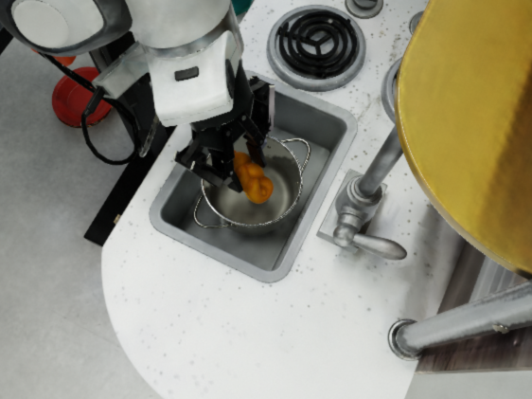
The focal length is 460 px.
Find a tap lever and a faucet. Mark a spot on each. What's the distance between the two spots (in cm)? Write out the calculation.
Tap lever: at (387, 249), depth ≈ 47.7 cm
Faucet: at (375, 170), depth ≈ 42.9 cm
Gap in the image plane ≈ 8.0 cm
Depth gap = 47.7 − 42.9 = 4.8 cm
Total distance = √(gap in the image plane² + depth gap²) = √(8.0² + 4.8²) = 9.3 cm
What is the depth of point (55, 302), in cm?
110.4
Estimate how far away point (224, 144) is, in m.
0.493
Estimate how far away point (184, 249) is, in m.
0.544
